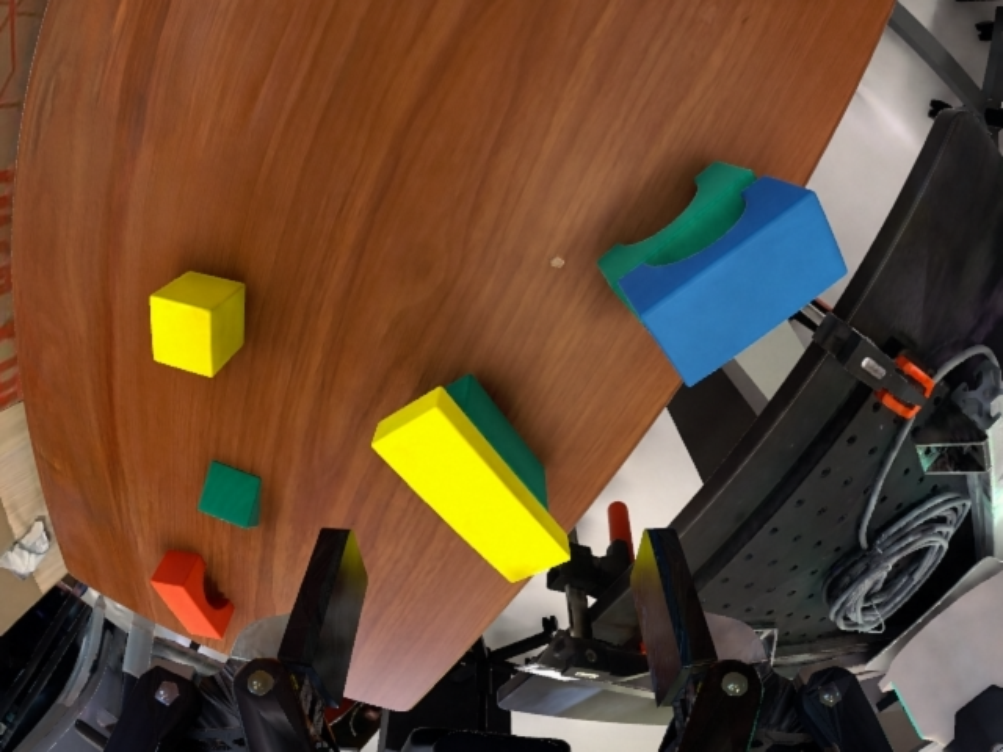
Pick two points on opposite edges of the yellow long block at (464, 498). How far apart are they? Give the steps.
Real size ~ 3.1 cm
Endpoints: (442, 518), (505, 464)
Apparent size = sqrt((505 - 442)**2 + (518 - 464)**2) = 83 px
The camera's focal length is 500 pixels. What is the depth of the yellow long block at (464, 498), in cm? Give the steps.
Distance from the camera = focal length * real size / apparent size = 500 * 3.1 / 83 = 18.7 cm
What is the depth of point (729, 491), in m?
0.272
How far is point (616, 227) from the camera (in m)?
0.171
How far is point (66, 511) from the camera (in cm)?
25.8
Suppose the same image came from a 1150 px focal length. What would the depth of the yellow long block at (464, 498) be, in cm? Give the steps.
Distance from the camera = focal length * real size / apparent size = 1150 * 3.1 / 83 = 43.0 cm
